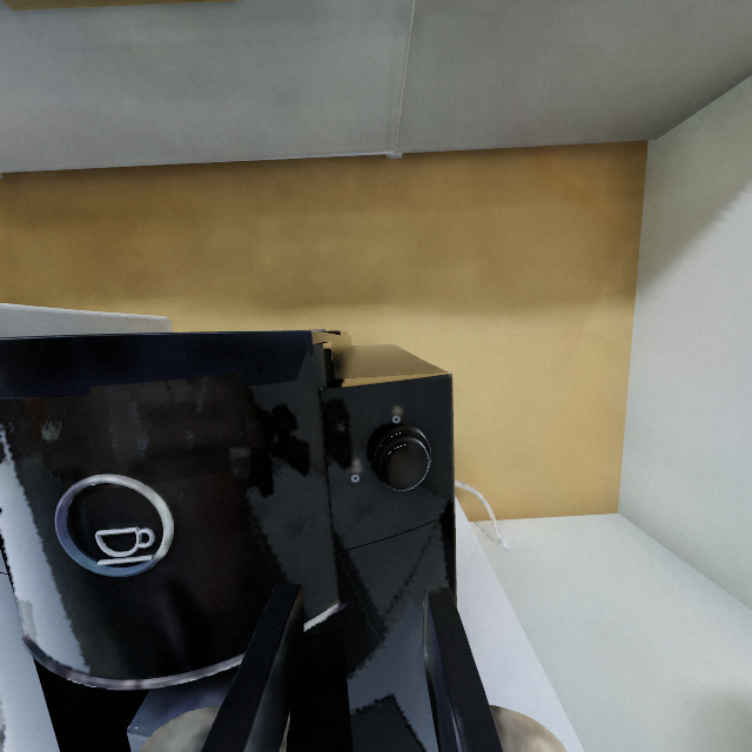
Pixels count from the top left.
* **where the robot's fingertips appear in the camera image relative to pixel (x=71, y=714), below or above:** Above.
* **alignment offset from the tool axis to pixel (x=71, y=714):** Left by 6 in, then down by 5 in.
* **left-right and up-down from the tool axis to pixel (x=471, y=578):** Right by 5 in, then down by 9 in.
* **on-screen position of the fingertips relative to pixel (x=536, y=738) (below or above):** Above.
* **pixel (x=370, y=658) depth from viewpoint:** 6 in.
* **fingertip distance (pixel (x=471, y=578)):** 16 in.
